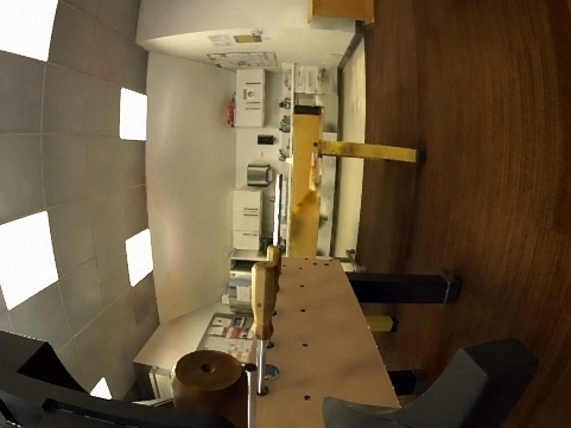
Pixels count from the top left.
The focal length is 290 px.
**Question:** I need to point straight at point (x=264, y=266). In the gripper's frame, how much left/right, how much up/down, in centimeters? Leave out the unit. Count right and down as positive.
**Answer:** [1.0, 3.4]

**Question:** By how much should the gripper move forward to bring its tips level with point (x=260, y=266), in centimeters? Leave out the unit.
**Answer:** 27.0

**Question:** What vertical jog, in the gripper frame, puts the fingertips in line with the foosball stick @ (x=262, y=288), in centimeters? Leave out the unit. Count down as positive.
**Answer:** 6.5

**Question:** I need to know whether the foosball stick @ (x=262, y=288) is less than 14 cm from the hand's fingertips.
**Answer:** no

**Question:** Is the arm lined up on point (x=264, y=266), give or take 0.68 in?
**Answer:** no

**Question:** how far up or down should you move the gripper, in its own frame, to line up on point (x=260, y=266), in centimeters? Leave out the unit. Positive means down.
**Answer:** 3.4

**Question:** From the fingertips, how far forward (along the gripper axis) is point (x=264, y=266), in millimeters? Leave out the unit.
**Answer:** 271

